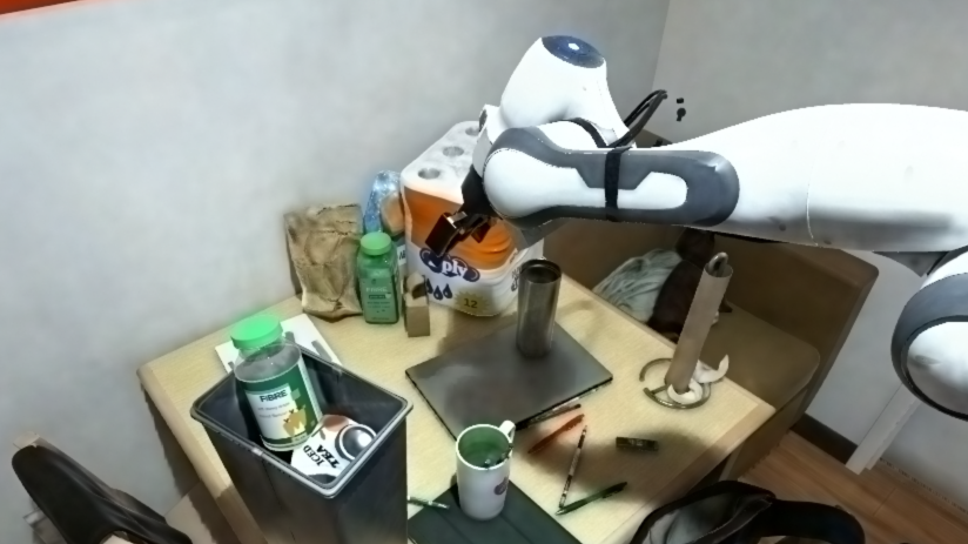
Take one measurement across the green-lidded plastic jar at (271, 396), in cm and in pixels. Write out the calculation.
True size: about 7.9 cm
Edge pixels: (247, 405), (311, 383)
Apparent size = sqrt((311 - 247)^2 + (405 - 383)^2) = 68 px
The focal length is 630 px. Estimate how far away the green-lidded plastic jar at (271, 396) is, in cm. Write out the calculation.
Distance from the camera = focal length * true size / apparent size = 630 * 7.9 / 68 = 73.2 cm
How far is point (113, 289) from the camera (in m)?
1.17
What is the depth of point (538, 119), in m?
0.68
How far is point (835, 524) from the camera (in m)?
0.90
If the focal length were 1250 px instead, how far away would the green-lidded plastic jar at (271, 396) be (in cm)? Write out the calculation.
Distance from the camera = focal length * true size / apparent size = 1250 * 7.9 / 68 = 145.2 cm
